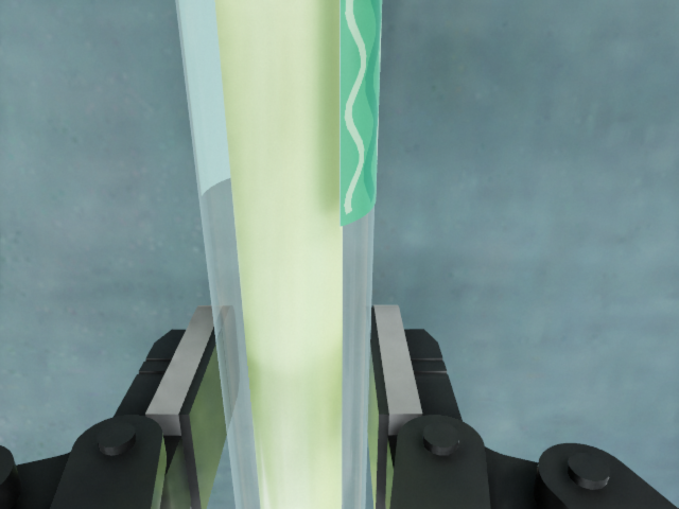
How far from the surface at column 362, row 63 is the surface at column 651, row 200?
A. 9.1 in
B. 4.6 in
B.
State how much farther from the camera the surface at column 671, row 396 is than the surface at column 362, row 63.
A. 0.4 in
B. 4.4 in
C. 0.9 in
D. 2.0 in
B.
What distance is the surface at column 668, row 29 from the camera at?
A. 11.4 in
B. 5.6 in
B.
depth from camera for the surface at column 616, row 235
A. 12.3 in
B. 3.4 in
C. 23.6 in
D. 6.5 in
D.
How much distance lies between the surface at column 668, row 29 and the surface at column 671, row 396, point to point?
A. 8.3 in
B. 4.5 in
B.
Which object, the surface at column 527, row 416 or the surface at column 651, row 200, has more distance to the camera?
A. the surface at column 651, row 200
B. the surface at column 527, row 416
B.
